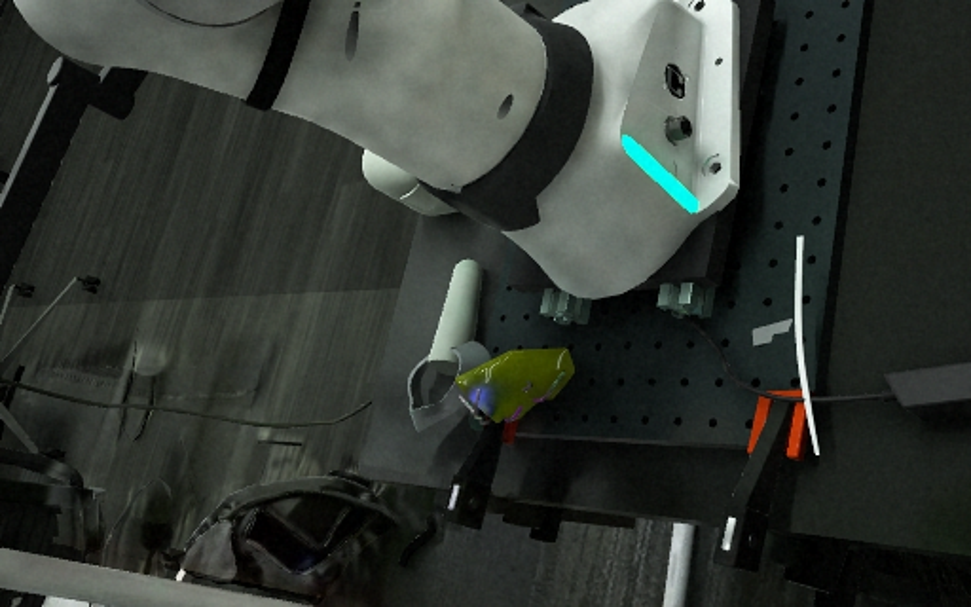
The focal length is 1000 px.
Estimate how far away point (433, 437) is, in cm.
80.0
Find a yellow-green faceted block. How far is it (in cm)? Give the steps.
Pixel: (528, 386)
Edges: (504, 354), (530, 407)
Span in pixels = √((530 − 504)² + (407 − 354)²) = 59 px
Actual span ≈ 4.3 cm
Depth = focal length × actual span / span in pixels = 1000 × 4.3 / 59 = 72.9 cm
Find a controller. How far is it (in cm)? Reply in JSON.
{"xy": [450, 349], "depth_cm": 77.5}
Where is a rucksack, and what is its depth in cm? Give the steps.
Pixel: (300, 545)
Edges: (277, 593), (303, 478)
Span in pixels = √((303 − 277)² + (593 − 478)²) = 118 px
Actual span ≈ 24.2 cm
Depth = focal length × actual span / span in pixels = 1000 × 24.2 / 118 = 205.1 cm
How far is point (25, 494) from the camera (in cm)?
185.4
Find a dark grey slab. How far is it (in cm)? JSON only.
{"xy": [947, 399], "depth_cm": 49.4}
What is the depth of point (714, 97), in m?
0.639
